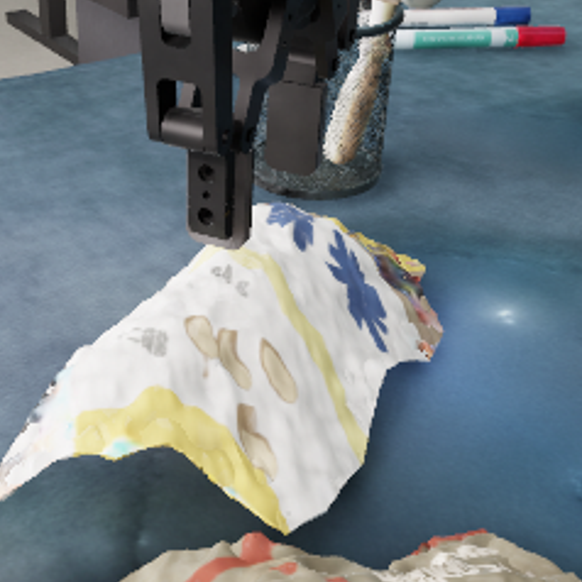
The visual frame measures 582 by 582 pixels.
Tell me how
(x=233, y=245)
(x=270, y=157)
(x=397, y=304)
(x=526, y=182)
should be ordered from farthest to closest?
(x=526, y=182) → (x=397, y=304) → (x=270, y=157) → (x=233, y=245)

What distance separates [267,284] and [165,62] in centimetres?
13.2

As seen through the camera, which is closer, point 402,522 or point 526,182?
point 402,522

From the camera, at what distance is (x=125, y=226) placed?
53.3cm

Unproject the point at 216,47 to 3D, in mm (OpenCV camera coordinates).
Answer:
(-21, -69, 283)

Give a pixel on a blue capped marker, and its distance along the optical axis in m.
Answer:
(470, 20), 0.851 m

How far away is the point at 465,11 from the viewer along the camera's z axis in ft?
2.788

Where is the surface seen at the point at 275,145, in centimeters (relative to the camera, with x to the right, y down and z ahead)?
(-0.7, -5.8, 40.2)

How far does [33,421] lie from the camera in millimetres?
354

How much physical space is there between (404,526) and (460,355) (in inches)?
4.36

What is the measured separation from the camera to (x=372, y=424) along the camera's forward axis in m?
0.403

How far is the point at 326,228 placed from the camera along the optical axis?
1.478ft

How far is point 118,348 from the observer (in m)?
0.364

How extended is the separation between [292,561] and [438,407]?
131 mm

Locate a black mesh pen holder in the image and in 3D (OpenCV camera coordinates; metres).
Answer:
(333, 179), at (0.024, -0.065, 0.585)

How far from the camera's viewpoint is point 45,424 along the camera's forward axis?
1.147 feet

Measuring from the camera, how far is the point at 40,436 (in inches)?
13.59

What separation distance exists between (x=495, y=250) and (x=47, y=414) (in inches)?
10.57

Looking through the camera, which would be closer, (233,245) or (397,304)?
(233,245)
